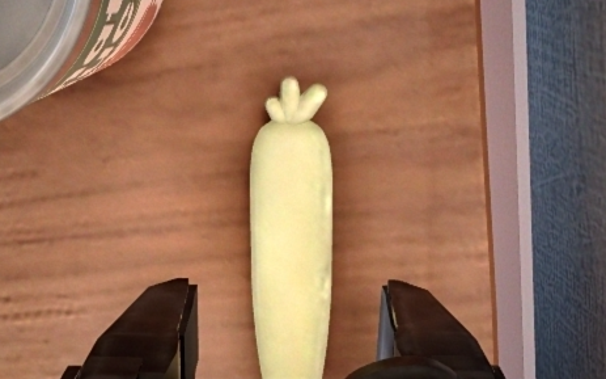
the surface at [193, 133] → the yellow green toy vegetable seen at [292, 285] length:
4.9 cm.
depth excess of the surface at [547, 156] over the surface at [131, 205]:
10.7 cm.
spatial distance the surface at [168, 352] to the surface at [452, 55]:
10.9 cm.
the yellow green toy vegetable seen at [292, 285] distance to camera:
21.8 cm.
